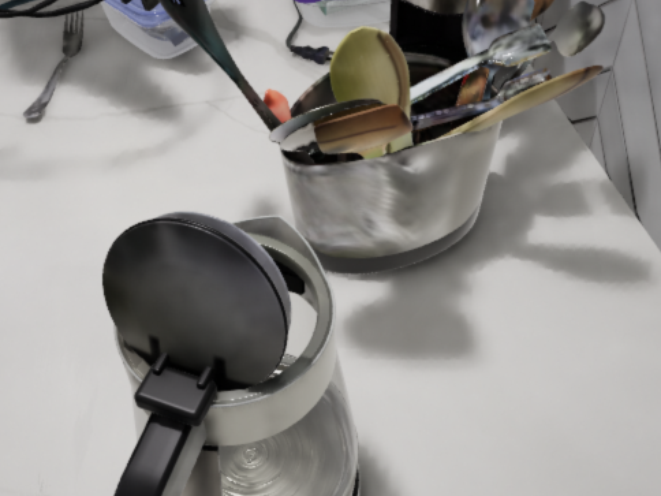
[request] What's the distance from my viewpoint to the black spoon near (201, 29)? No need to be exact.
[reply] Approx. 66 centimetres.
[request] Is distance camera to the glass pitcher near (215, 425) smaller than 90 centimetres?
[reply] Yes.
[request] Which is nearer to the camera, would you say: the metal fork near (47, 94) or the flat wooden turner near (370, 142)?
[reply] The flat wooden turner.
